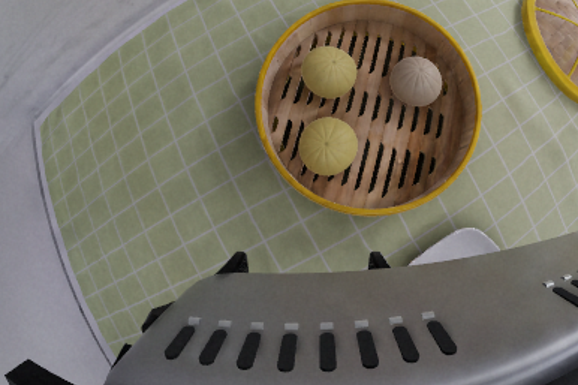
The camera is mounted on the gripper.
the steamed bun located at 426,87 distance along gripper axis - 14 cm
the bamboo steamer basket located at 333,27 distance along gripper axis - 22 cm
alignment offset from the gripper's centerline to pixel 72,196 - left by 37 cm and down by 6 cm
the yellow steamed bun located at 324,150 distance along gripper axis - 12 cm
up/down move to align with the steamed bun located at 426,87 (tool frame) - up by 8 cm
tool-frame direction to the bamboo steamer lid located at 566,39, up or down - up
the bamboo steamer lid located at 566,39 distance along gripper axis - 21 cm
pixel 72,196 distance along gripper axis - 16 cm
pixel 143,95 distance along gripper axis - 22 cm
